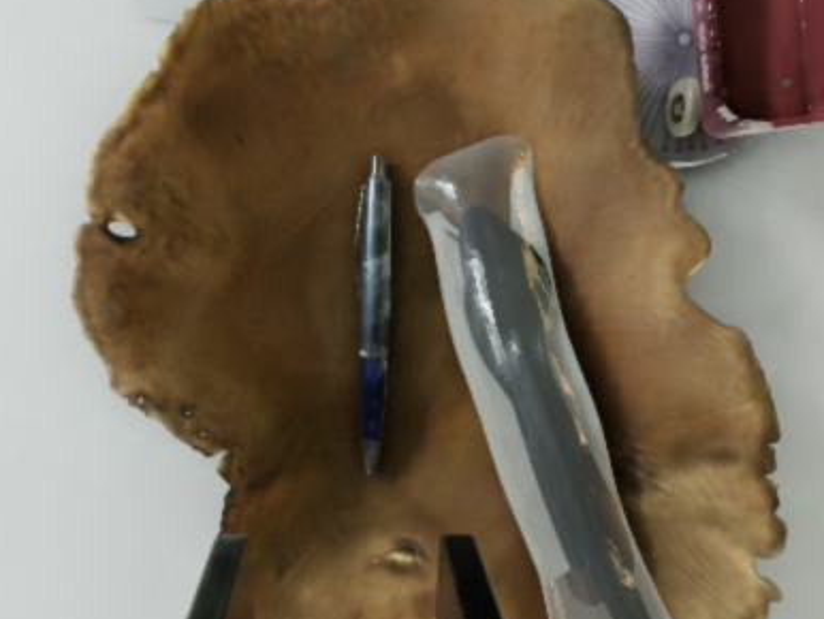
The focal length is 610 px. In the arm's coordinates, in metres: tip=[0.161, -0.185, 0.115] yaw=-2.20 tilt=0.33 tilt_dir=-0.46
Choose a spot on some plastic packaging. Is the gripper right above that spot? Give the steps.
Plastic packaging: at (487, 323)
Going straight down, the gripper lands at: (365, 455)
Offset right in the picture ~ 0.048 m
Offset up in the picture ~ 0.058 m
Picture right, in the arm's axes = (cos(yaw), sin(yaw)) = (cos(-2.20), sin(-2.20)) = (-0.589, -0.808)
Picture up, in the arm's axes = (-sin(yaw), cos(yaw)) = (0.808, -0.589)
Move = offset right * picture right + offset up * picture up = 0.048 * (-0.589, -0.808) + 0.058 * (0.808, -0.589) = (0.019, -0.073) m
Goal = tip + move = (0.161, -0.185) + (0.019, -0.073) = (0.180, -0.258) m
Length of the move = sqrt(0.019**2 + (-0.073)**2) = 0.075 m
Lined up (within 0.02 m)? 0.075 >= 0.02, so no
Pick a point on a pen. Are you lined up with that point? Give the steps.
Pen: at (374, 282)
Going straight down, the gripper lands at: (365, 455)
Offset right in the picture ~ 0.003 m
Offset up in the picture ~ 0.075 m
Picture right, in the arm's axes = (cos(yaw), sin(yaw)) = (cos(-2.20), sin(-2.20)) = (-0.589, -0.808)
Picture up, in the arm's axes = (-sin(yaw), cos(yaw)) = (0.808, -0.589)
Move = offset right * picture right + offset up * picture up = 0.003 * (-0.589, -0.808) + 0.075 * (0.808, -0.589) = (0.059, -0.047) m
Goal = tip + move = (0.161, -0.185) + (0.059, -0.047) = (0.220, -0.232) m
Length of the move = sqrt(0.059**2 + (-0.047)**2) = 0.075 m
Lined up (within 0.02 m)? 0.075 >= 0.02, so no
